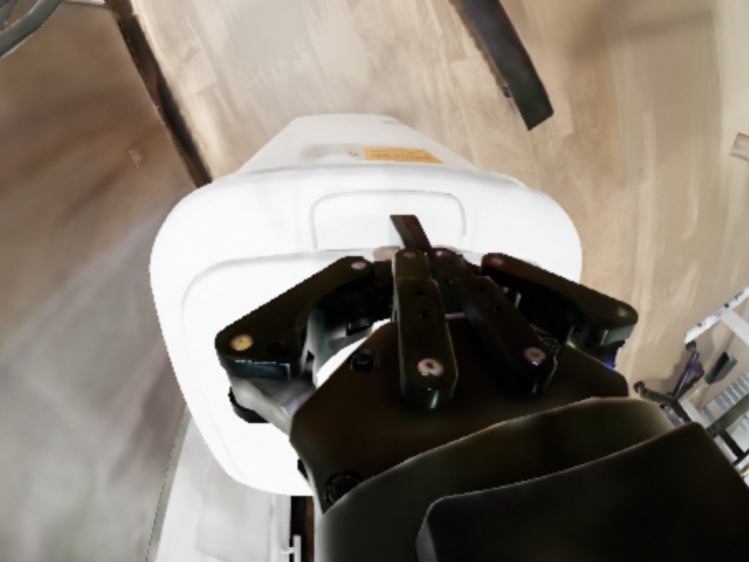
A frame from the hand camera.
Question: How big is the sideways gap from the hand to pixel 57,189, and which way?
Answer: Approximately 354 millimetres left.

Question: to point at pixel 154,419 how must the gripper move in left right and up down
Answer: Roughly 259 millimetres left and 271 millimetres down.

Question: Give the distance from the end effector fingertips to pixel 475,222.
Answer: 56 millimetres from the fingertips.

